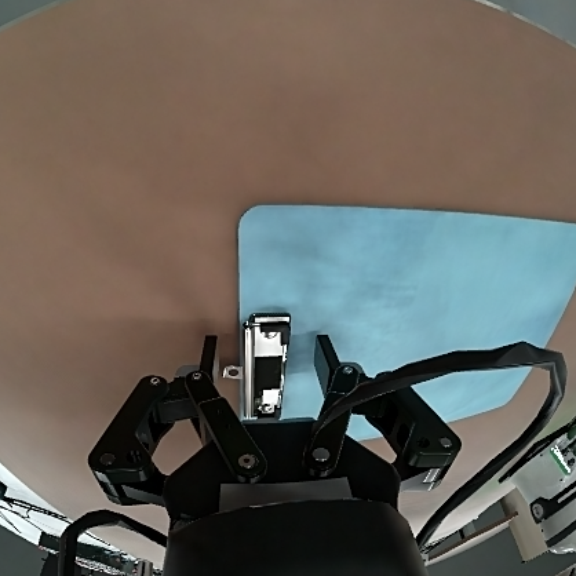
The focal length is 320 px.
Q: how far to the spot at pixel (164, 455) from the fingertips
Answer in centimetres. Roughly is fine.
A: 18 centimetres.
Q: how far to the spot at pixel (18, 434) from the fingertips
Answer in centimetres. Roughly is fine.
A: 33 centimetres.
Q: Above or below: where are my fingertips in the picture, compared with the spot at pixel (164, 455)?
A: Above.
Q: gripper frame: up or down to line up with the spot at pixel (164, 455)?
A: Down.
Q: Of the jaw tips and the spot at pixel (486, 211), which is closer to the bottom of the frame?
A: The jaw tips.
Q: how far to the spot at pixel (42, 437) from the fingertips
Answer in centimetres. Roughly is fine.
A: 29 centimetres.
